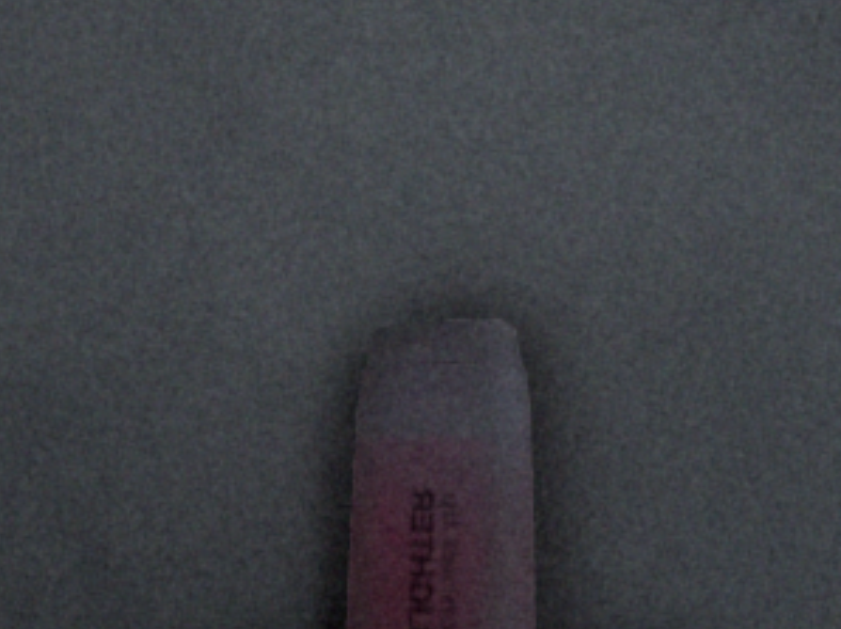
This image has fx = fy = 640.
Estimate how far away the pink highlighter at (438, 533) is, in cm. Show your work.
True size ≈ 2.4 cm
Edges: (349, 533), (533, 533)
Size in pixels = 533 - 349 = 184 px
Depth = focal length · true size / size in pixels = 640 · 2.4 / 184 = 8.3 cm
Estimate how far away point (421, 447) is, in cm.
8.3
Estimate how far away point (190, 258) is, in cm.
11.0
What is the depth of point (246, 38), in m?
0.12
